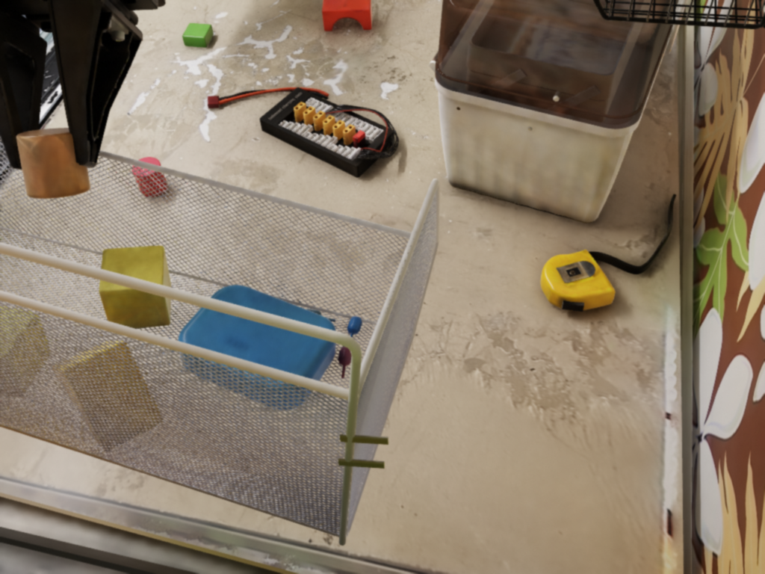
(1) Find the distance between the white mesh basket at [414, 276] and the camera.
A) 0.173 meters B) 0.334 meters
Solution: B
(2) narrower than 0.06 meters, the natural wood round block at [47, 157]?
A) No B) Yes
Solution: B
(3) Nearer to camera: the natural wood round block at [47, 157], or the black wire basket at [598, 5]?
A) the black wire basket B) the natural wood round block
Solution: B
